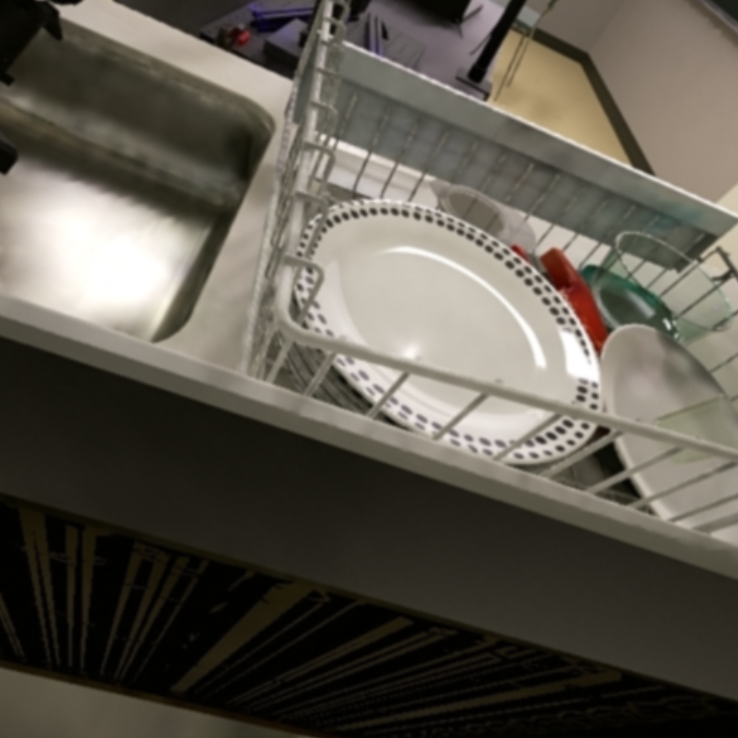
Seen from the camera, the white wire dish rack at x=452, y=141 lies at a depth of 58.8 centimetres.
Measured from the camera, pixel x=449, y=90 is 53.2 centimetres away.
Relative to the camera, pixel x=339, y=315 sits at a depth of 36.8 centimetres.
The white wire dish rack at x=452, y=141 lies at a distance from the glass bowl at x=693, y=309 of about 35.1 centimetres.
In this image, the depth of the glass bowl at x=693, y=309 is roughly 65.8 centimetres.
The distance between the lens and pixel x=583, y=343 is 45.5 centimetres.
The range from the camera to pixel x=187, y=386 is 19.8 centimetres.
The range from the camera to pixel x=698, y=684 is 40.2 centimetres.
